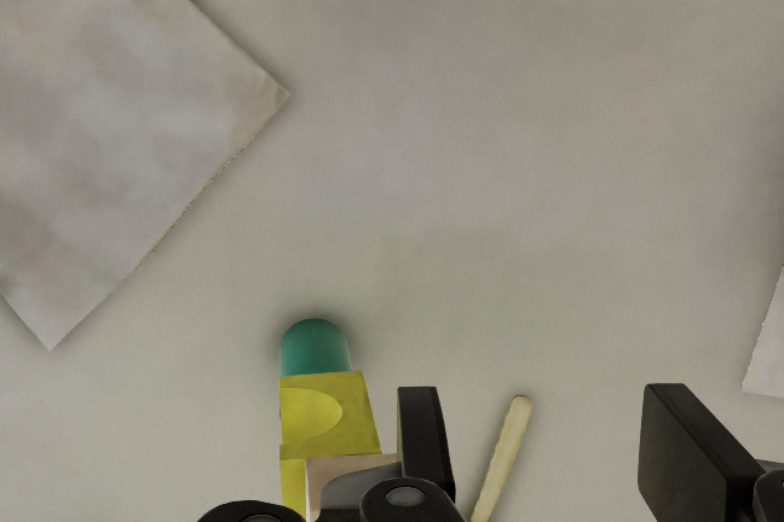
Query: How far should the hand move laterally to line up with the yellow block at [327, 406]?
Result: left 4.2 centimetres
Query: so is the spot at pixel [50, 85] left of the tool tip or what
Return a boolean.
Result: true
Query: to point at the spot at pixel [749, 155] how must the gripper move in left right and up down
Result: right 13.3 centimetres; up 2.4 centimetres
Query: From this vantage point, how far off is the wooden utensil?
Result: 39.9 centimetres
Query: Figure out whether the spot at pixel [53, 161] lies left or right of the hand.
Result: left
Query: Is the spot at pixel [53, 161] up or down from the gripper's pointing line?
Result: up
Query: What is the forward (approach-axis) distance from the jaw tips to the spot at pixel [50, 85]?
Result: 19.4 centimetres
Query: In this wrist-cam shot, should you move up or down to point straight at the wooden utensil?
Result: down
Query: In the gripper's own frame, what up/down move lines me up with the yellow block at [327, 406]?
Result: down 4.7 centimetres
